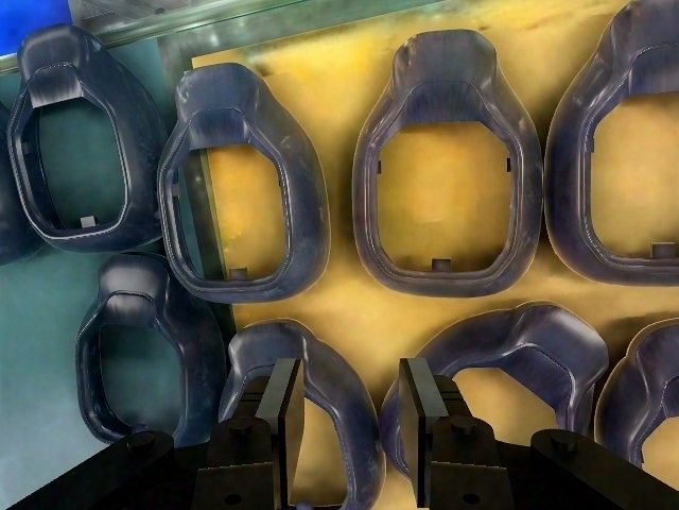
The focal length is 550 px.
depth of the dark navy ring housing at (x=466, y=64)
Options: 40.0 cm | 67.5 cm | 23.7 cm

23.7 cm

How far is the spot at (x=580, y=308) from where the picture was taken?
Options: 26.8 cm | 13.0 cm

26.8 cm

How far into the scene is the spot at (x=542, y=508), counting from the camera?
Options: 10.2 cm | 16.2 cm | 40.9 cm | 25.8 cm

10.2 cm

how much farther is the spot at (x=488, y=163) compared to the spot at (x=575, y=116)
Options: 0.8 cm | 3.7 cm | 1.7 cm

3.7 cm

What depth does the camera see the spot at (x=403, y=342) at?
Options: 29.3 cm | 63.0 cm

29.3 cm

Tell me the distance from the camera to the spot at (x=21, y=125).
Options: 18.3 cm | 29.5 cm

29.5 cm

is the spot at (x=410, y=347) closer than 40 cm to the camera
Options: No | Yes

Yes

